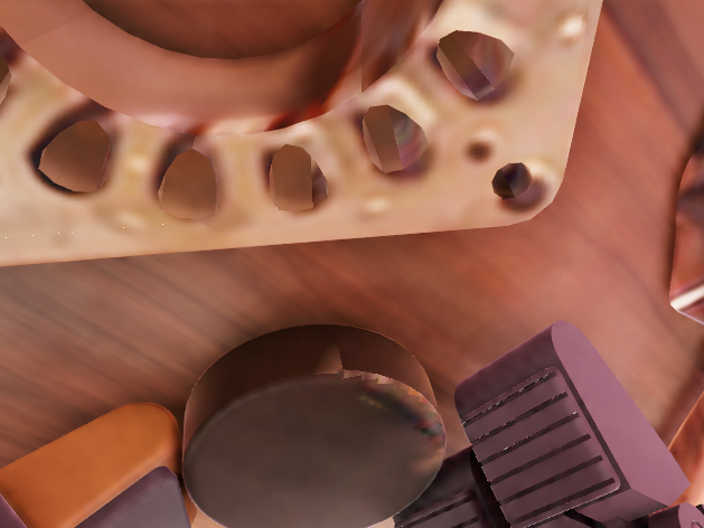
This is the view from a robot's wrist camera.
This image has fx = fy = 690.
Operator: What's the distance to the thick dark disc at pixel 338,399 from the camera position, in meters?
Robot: Looks like 0.112 meters.
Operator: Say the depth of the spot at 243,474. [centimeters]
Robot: 11.9 centimeters, roughly.
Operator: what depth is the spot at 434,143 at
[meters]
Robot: Roughly 0.076 meters.
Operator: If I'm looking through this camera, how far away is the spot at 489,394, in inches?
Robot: The depth is 4.6 inches.
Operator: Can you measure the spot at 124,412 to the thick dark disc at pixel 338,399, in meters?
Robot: It's about 0.040 meters.
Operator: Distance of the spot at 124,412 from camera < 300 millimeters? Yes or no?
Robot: yes
